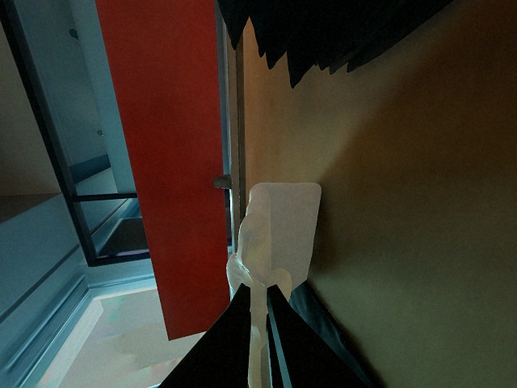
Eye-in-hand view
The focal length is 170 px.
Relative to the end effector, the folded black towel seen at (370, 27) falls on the right.
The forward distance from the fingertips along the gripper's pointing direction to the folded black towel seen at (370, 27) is 1.7 in.
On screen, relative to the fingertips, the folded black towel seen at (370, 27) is higher.
